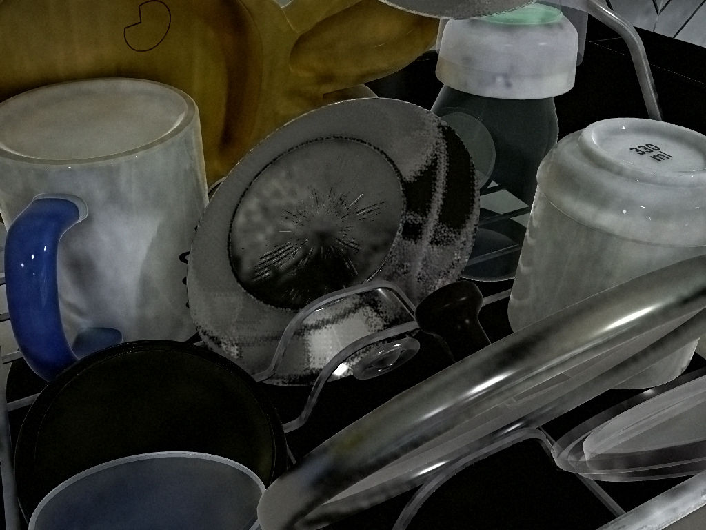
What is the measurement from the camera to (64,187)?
0.216m

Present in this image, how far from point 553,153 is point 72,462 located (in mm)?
205

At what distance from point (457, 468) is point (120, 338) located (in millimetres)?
147

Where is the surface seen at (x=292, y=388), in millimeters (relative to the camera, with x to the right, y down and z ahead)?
(-31, 64, 327)

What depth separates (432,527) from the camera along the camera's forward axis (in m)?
0.264

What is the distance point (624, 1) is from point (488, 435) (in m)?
0.521

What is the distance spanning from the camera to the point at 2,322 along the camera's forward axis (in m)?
0.377

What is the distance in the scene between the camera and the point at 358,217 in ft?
0.922

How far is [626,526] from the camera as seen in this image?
5.25 inches

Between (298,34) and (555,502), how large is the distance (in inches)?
9.50

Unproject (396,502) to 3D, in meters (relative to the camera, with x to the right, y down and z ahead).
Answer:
(0.019, 0.103, 0.273)

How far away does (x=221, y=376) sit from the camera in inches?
8.87

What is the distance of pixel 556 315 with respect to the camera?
117mm

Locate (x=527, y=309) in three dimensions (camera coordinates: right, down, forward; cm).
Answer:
(7.6, 1.9, 27.3)

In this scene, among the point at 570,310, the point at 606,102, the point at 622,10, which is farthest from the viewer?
the point at 622,10

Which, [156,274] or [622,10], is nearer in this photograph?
[156,274]

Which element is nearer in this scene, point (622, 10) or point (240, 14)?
point (240, 14)

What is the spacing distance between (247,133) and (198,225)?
12.7 cm

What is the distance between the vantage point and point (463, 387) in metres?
0.114

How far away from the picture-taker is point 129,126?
0.806 ft

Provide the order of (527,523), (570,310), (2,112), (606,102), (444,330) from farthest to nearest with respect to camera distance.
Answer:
(606,102) > (527,523) > (2,112) > (444,330) > (570,310)

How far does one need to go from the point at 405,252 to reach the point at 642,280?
183 millimetres

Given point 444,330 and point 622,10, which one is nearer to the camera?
point 444,330
